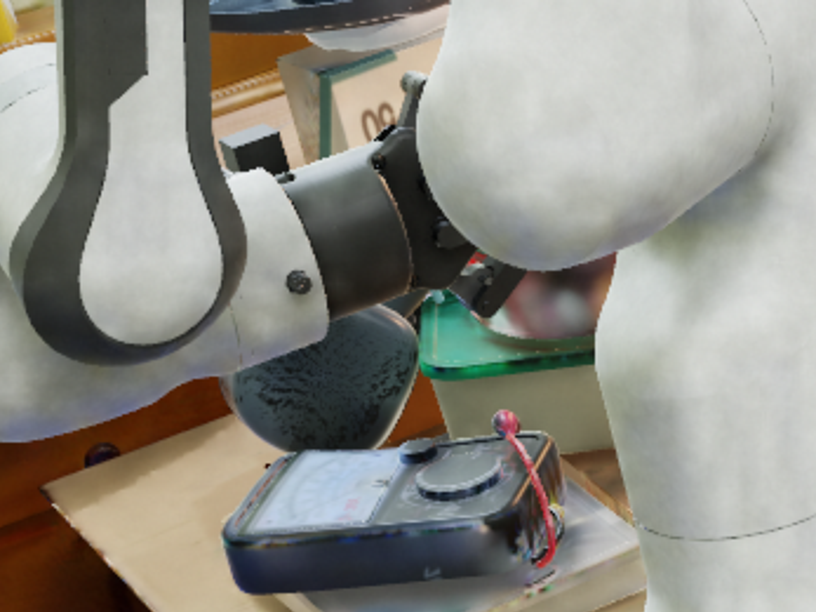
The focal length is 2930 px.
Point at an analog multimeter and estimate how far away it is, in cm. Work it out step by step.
Location: (497, 504)
Endpoints: (223, 528), (564, 483)
Apparent size = √((564 - 223)² + (528 - 483)²) = 344 px
Actual size ≈ 18.2 cm
Depth = focal length · actual size / apparent size = 2930 · 18.2 / 344 = 155.0 cm
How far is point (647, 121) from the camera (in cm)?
112.0
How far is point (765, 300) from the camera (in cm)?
122.0
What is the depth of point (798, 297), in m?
1.222
